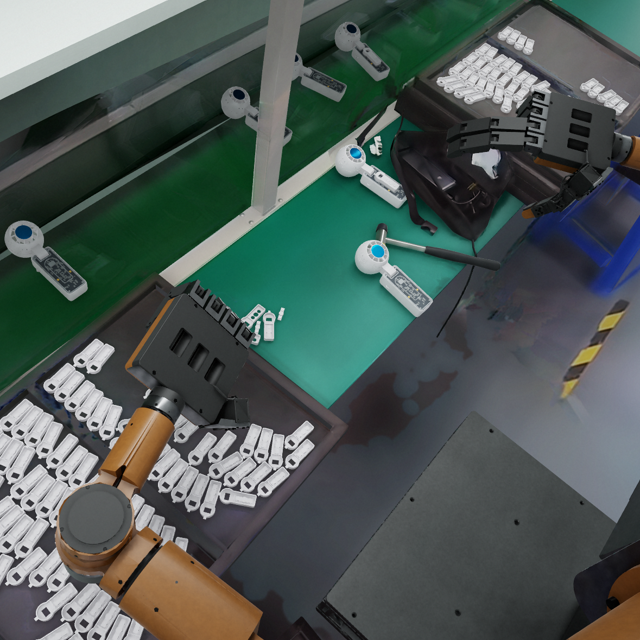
Find the depth of the cover located at 43,484. (in mm) Leave out the unit. -> 931
What is the distance between the camera and point 550,151? (in mm) Leave out the unit. -> 1052
Is point 81,539 less than 1100 mm away from where the picture was taken? -> Yes
Tell me whether point 31,420 is closer to the camera than the white handheld fan located at 373,264. -> Yes
What's nearer the camera in this picture, point 204,576 or the black bag located at 474,179? -> point 204,576
the camera and point 499,621 less than 3000 mm apart? -> Yes
Guess how far point 300,67 is from the lens. (in mm) Leave out the unit. -> 1467
